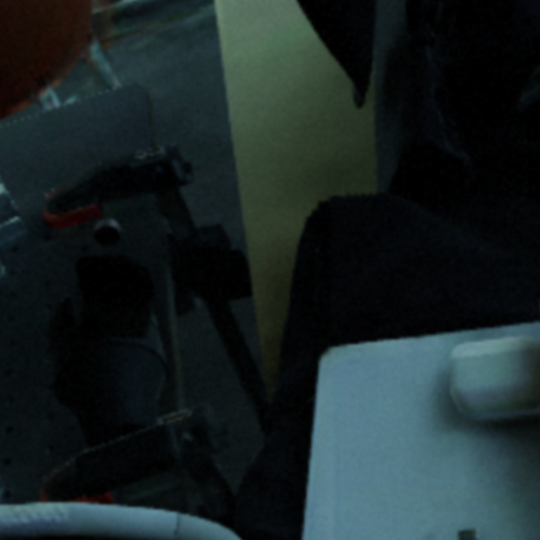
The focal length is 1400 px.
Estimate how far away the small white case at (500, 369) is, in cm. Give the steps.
Physical size ≈ 4.4 cm
Edges: (497, 339), (507, 419)
Size in the image = √((507 - 497)² + (419 - 339)²) = 81 px
Depth = focal length × physical size / size in the image = 1400 × 4.4 / 81 = 76.0 cm
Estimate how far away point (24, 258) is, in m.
0.96
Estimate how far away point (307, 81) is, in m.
1.12
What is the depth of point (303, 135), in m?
1.06
